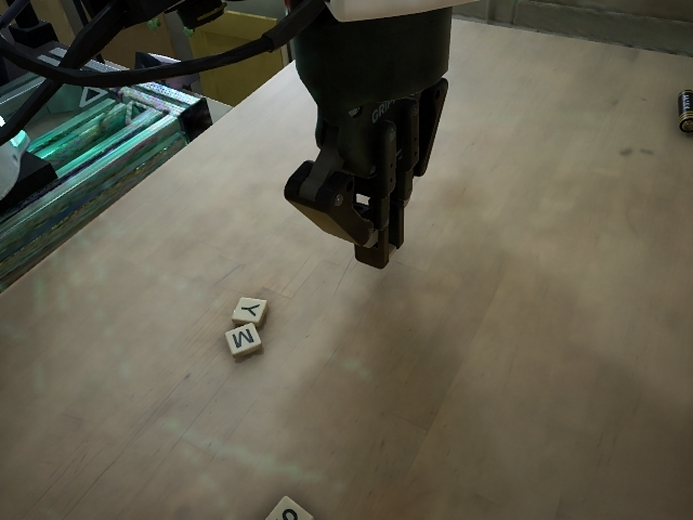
For this image, determine the depth of point (x=126, y=152). Tell me briefly.
It's about 54.6 cm away.
I need to know: is point (x=370, y=222) over 20 cm from the camera? (yes/no)
Yes.
If I'm looking through this camera, how far away is point (x=43, y=518)? Tell me briefly.
27.4 cm from the camera.
how far is point (x=43, y=518) from point (x=200, y=460) in real life
Tell me briefly.
About 7.9 cm apart.
Which of point (x=193, y=27) and point (x=332, y=395) is the camera farther from? Tell me briefly.
Point (x=332, y=395), I'd say.
